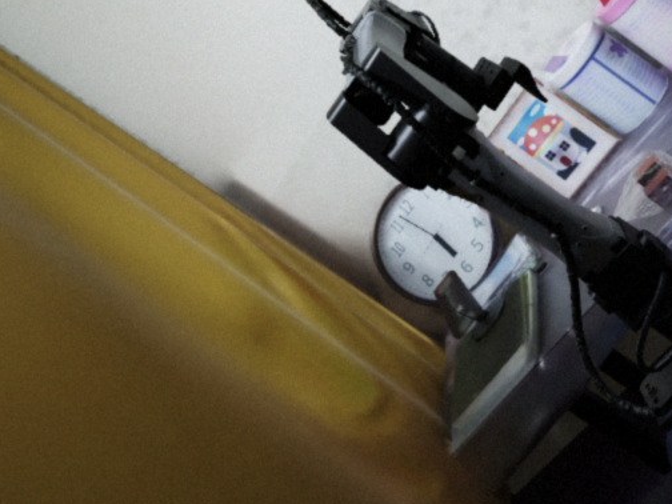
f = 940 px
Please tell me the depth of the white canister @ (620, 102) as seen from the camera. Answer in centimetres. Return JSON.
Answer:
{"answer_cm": 164}
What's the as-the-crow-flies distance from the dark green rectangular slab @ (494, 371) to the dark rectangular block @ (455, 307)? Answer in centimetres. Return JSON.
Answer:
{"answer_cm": 21}
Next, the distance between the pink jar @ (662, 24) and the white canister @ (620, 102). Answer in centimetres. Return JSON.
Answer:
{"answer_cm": 14}
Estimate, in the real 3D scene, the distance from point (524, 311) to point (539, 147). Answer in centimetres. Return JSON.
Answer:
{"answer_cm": 38}
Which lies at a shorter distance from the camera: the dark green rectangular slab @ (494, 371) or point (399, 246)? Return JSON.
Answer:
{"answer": "dark green rectangular slab @ (494, 371)"}
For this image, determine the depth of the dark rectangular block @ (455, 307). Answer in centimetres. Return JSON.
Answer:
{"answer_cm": 166}
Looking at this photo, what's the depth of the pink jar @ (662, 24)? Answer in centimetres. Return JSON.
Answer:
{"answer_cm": 158}
